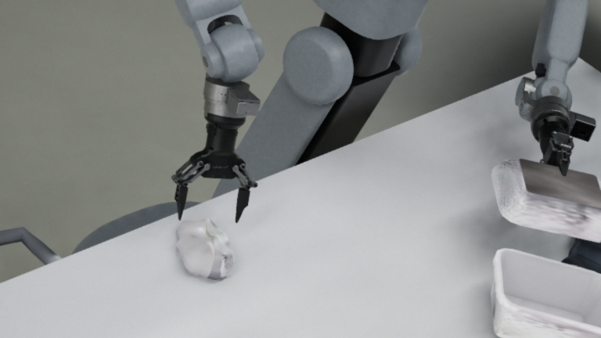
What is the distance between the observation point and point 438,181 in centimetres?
418.9

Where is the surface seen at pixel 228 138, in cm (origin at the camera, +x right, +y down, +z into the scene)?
(-11.9, -5.0, 369.3)

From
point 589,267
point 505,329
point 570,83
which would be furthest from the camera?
point 570,83

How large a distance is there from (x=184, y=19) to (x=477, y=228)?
2.469ft

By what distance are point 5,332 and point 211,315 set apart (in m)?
0.368

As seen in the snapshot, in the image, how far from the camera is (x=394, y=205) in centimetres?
407.4

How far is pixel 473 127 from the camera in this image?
439.3 centimetres

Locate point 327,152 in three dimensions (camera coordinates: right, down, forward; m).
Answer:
(0.052, -0.032, 4.279)

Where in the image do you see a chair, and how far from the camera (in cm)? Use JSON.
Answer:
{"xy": [21, 232], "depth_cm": 379.0}

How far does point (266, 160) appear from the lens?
13.971ft

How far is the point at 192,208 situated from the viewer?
3868 millimetres

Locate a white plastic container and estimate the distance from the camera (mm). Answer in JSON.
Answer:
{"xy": [538, 203], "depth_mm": 3924}

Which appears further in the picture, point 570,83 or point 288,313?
point 570,83

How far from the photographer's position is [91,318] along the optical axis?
3536 millimetres

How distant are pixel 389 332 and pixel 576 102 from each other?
3.406 ft

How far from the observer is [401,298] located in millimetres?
3840

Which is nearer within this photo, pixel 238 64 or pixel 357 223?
pixel 238 64

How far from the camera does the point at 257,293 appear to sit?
12.218 ft

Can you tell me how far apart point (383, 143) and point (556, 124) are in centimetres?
33.2
